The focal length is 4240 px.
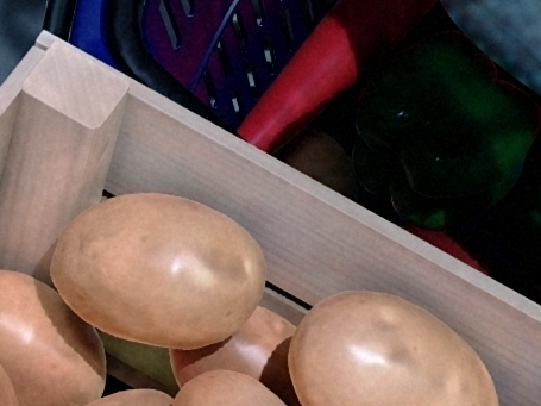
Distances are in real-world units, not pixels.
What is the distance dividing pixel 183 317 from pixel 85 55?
106 mm

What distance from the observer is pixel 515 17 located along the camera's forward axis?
6.350 feet

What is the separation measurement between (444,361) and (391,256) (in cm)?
5.0

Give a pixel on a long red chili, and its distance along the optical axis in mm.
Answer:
(328,63), 1970 mm

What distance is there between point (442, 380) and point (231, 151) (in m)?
0.117

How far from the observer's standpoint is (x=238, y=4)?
6.236 feet

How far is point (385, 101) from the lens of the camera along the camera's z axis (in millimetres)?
1960

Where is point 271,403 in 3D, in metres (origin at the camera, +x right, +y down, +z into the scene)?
(0.000, 0.072, 1.527)

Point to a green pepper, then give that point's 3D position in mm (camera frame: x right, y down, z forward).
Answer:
(473, 147), at (94, -26, 1960)

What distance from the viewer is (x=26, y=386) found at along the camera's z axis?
5.183 ft

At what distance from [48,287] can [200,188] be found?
0.072 m

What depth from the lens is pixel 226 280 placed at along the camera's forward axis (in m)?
1.533

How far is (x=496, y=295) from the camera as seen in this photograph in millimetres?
1533

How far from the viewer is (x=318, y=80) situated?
196.7 cm

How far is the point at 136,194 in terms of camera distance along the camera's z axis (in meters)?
1.554

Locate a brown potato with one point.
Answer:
(359,361)

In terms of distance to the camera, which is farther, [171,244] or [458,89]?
[458,89]

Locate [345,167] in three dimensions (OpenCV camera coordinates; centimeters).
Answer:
(3.5, -1.7, 199.6)

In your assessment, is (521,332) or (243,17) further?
(243,17)

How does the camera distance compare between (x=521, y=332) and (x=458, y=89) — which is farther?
(x=458, y=89)
